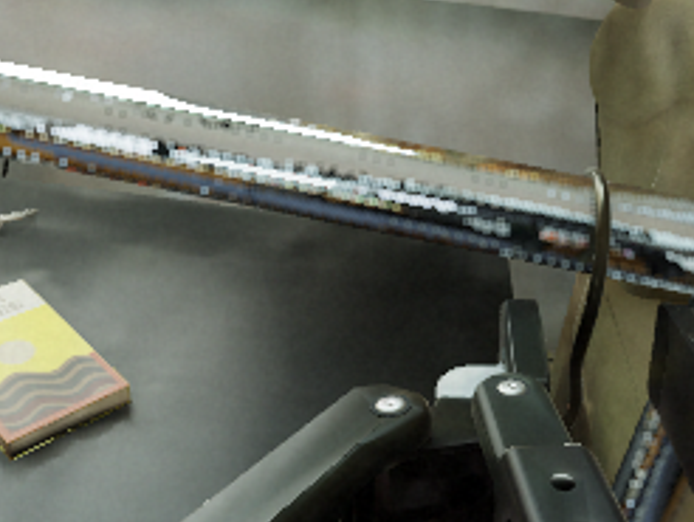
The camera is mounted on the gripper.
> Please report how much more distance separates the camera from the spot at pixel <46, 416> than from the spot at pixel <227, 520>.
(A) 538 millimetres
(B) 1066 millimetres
(A)
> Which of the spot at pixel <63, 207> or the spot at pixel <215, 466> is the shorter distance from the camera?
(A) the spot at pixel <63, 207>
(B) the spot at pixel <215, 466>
(B)
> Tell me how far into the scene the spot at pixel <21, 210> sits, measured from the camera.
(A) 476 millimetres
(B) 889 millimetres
(B)
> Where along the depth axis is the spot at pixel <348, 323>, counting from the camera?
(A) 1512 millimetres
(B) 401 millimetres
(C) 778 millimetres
(C)
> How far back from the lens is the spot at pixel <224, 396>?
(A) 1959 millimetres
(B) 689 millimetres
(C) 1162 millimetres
(B)
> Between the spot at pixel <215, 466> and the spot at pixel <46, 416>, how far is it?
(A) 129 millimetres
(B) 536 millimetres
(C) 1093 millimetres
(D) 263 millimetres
(A)
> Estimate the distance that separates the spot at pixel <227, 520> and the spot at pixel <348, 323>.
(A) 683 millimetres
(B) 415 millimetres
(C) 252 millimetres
(A)
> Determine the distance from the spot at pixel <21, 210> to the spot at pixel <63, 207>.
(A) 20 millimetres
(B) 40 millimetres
(B)
